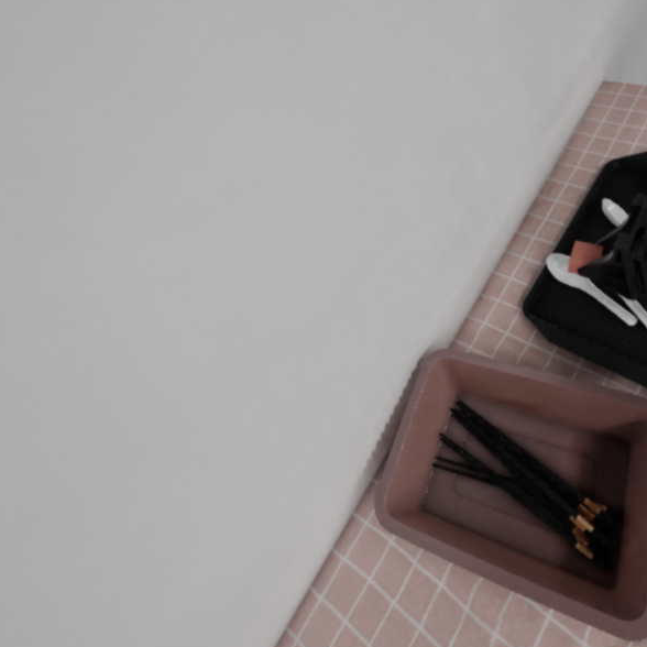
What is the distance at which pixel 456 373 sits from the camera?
587 millimetres

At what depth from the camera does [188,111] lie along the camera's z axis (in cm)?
24.7

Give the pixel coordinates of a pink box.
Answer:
(627,604)

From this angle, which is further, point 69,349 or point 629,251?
point 629,251

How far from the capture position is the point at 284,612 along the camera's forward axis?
1.945ft

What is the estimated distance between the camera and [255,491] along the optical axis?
44.7cm

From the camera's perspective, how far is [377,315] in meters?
0.476

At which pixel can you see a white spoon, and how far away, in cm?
(559, 272), 61.7 cm

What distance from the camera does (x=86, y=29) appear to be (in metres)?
0.202

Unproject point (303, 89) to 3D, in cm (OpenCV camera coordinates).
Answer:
(-1.3, -16.7, 28.6)

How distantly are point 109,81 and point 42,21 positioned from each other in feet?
0.102

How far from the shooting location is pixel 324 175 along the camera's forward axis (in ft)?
1.095

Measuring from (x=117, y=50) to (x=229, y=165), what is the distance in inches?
3.22

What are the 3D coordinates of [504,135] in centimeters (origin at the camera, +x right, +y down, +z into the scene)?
(25.6, -26.8, 52.6)

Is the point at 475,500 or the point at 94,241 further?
the point at 475,500

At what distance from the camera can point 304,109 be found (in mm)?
294

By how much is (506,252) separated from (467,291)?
0.133 metres

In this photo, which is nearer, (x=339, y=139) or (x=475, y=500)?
(x=339, y=139)

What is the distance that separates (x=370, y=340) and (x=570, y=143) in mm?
633
